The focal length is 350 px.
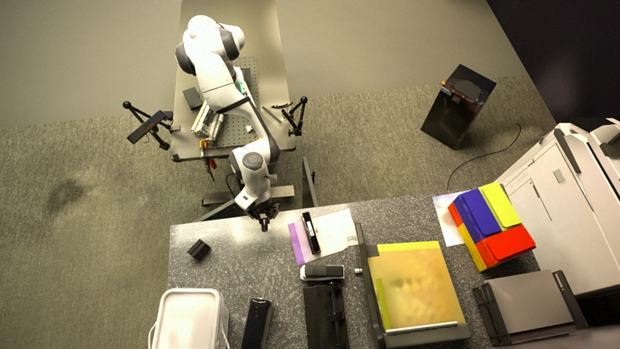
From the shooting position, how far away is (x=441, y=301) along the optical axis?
4.191ft

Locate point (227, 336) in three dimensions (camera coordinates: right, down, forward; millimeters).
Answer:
(-293, 578, 1260)

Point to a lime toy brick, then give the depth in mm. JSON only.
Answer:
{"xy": [488, 190], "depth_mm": 1381}

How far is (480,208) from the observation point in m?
1.346

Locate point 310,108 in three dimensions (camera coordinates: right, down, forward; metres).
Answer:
(0.002, -0.524, 2.818)

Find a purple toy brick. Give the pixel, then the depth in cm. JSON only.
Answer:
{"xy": [482, 229], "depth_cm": 130.6}

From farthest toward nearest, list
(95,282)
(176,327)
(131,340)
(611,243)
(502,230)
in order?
(95,282) > (131,340) > (611,243) > (502,230) > (176,327)

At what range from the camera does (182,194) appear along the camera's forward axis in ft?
8.045

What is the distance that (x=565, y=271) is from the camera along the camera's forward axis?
167.9 centimetres

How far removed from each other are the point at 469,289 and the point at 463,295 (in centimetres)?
3.3

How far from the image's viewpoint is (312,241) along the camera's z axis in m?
1.379

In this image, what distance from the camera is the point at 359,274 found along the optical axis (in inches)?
53.87

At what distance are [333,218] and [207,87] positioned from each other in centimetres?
71.3

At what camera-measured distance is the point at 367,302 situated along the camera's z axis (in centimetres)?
127.9

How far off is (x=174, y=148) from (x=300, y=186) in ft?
3.309

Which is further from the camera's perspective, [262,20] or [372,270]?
[262,20]

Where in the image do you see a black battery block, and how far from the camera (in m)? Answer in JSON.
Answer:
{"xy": [200, 250], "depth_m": 1.341}

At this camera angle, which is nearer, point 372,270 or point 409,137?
point 372,270

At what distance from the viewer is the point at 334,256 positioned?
140.0 centimetres

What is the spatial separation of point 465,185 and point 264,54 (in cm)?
165.1
